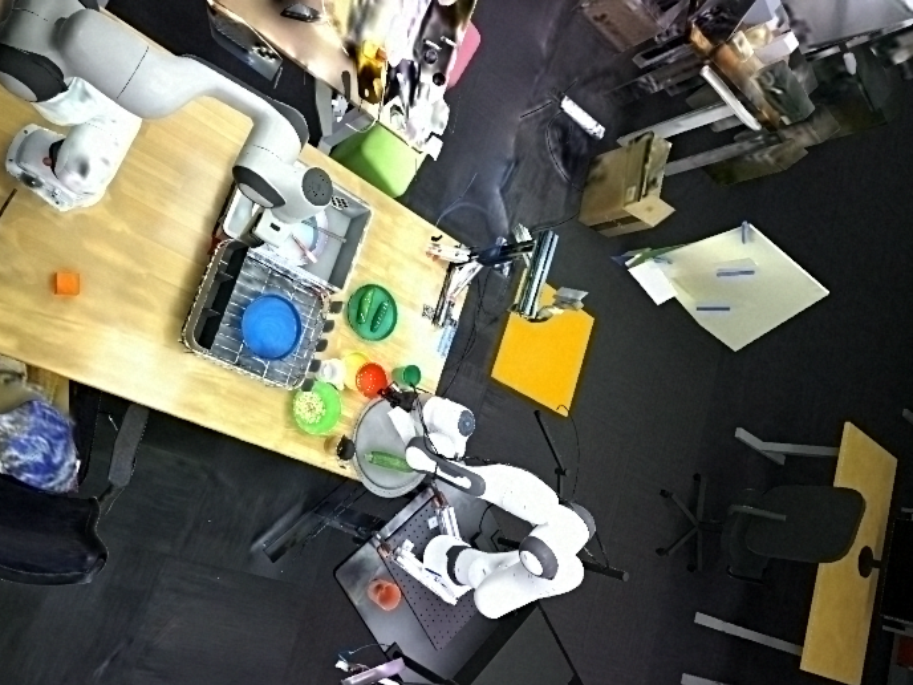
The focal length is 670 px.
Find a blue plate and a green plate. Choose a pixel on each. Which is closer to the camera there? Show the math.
Blue plate: at (270, 316), depth ≈ 188.8 cm
Green plate: at (389, 320), depth ≈ 220.9 cm
Compare the depths: 188.8 < 220.9
Answer: blue plate
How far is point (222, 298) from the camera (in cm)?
179.1
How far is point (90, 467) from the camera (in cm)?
240.6
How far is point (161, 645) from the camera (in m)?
2.544
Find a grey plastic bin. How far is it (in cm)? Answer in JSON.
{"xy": [333, 279], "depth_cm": 205.3}
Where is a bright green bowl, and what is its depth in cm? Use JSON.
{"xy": [327, 420], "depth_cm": 205.1}
